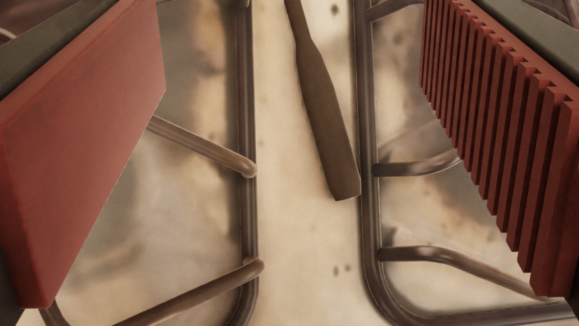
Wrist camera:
### How far is the dark burner grate at (215, 289) away from the spot at (505, 182)? [inches] Roughly is fine. Digits only.
6

### Which lies at a shorter distance from the camera: the dark burner grate at (215, 289) or the spot at (242, 143)?
dark burner grate at (215, 289)

### How far into the scene is the spot at (505, 182), counting from the camera? [inches] Roughly is fine. Digits only.
3

